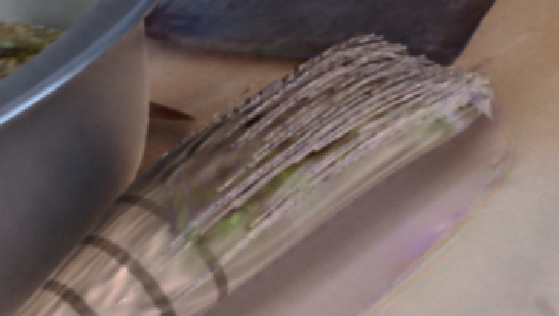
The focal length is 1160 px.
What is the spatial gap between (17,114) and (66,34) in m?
0.042

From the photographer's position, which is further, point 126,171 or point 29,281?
point 126,171

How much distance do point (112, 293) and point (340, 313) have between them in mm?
79

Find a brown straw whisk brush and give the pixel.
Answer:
(146, 240)

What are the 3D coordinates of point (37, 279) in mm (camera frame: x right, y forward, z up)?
(-84, 408, -42)

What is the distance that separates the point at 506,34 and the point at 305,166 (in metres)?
0.179

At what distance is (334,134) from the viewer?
1.420 ft

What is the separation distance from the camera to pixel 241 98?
554 millimetres

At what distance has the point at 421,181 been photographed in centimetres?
46.0

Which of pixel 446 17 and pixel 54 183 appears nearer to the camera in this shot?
pixel 54 183

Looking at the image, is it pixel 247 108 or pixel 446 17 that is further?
pixel 446 17

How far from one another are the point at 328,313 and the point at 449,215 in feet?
0.219

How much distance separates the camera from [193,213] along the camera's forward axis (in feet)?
1.305

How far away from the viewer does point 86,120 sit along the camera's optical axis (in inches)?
15.84

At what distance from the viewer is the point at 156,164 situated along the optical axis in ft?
1.420

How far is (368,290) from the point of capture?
0.409 m

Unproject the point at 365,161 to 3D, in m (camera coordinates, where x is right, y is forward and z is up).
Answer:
(0.032, 0.429, -0.001)

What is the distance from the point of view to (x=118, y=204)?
0.416m
